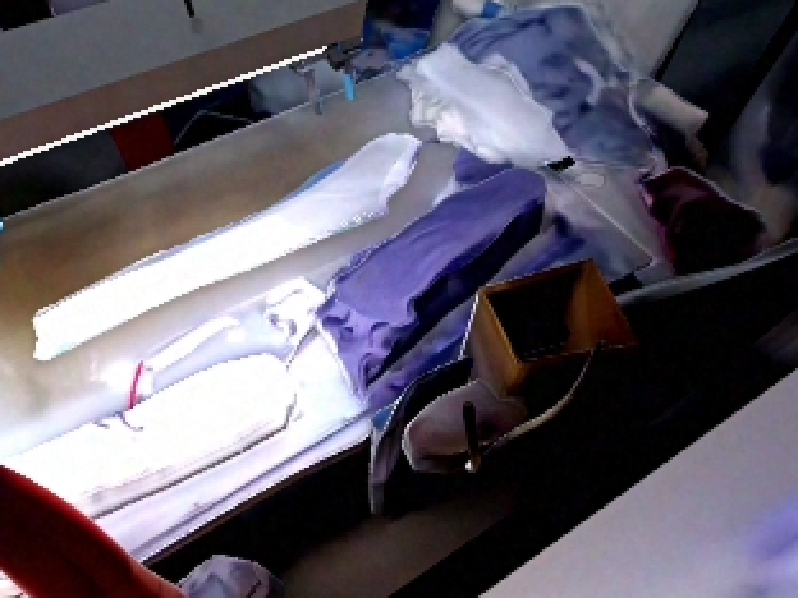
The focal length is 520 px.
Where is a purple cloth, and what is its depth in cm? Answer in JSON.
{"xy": [390, 307], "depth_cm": 86.9}
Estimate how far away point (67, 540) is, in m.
0.401
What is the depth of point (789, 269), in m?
0.711
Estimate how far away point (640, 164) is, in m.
1.173
